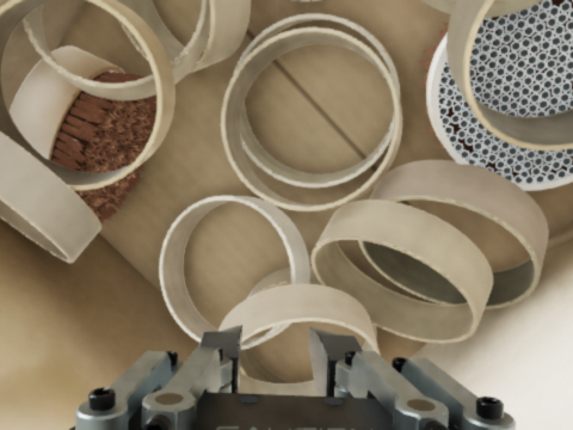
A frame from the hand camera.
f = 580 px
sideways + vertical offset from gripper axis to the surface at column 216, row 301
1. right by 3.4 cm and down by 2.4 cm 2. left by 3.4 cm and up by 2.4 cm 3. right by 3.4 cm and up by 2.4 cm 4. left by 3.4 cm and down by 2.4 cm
4. left by 3.4 cm and down by 2.4 cm
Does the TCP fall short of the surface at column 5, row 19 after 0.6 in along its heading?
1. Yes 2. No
1. Yes
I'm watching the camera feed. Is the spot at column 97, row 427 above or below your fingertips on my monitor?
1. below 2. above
1. below
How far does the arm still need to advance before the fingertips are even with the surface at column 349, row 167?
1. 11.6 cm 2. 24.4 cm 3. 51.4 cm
1. 11.6 cm
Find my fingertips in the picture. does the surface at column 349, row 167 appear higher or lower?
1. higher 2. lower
1. higher
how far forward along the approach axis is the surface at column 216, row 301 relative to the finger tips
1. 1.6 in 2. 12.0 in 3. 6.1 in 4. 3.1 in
3. 6.1 in
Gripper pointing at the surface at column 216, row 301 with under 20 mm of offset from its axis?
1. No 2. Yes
1. No
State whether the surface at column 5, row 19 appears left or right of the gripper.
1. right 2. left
2. left
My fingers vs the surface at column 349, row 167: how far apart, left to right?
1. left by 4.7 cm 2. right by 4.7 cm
2. right by 4.7 cm
